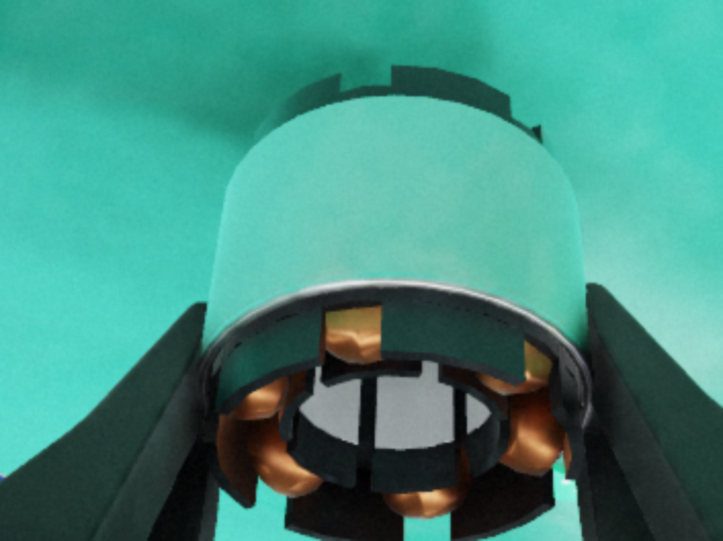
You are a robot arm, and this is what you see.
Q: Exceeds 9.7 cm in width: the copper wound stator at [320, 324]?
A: nope
